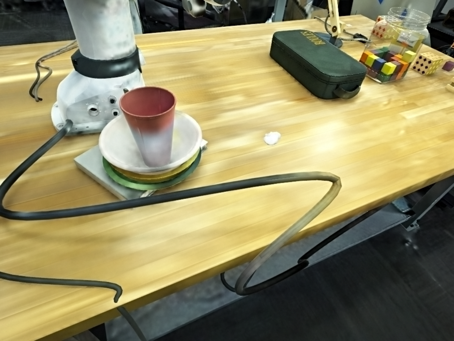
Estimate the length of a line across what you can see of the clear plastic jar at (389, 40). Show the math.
Physical span ≈ 15.1 cm
Edge pixels: (372, 30), (415, 56)
Span in pixels = √((415 − 372)² + (56 − 30)²) = 50 px
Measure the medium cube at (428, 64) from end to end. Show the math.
Physical span ≈ 7.4 cm
Edge pixels: (417, 57), (436, 69)
Span in pixels = √((436 − 417)² + (69 − 57)²) = 22 px
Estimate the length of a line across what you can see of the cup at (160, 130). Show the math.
Physical span ≈ 12.7 cm
Edge pixels: (141, 87), (171, 156)
Span in pixels = √((171 − 141)² + (156 − 87)²) = 75 px
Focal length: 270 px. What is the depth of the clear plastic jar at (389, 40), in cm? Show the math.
Distance = focal length × physical span ÷ span in pixels = 270 × 15.1 ÷ 50 = 81.5 cm
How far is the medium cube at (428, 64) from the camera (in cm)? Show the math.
Distance = focal length × physical span ÷ span in pixels = 270 × 7.4 ÷ 22 = 90.8 cm
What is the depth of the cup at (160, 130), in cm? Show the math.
Distance = focal length × physical span ÷ span in pixels = 270 × 12.7 ÷ 75 = 45.7 cm
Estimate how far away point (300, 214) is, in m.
0.490
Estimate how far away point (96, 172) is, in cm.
49.6
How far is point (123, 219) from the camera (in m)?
0.456
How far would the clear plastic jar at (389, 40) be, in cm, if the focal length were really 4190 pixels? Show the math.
Distance = focal length × physical span ÷ span in pixels = 4190 × 15.1 ÷ 50 = 1265.4 cm
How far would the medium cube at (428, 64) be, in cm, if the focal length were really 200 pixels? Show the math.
Distance = focal length × physical span ÷ span in pixels = 200 × 7.4 ÷ 22 = 67.3 cm
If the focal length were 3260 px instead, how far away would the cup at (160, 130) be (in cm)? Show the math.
Distance = focal length × physical span ÷ span in pixels = 3260 × 12.7 ÷ 75 = 552.0 cm
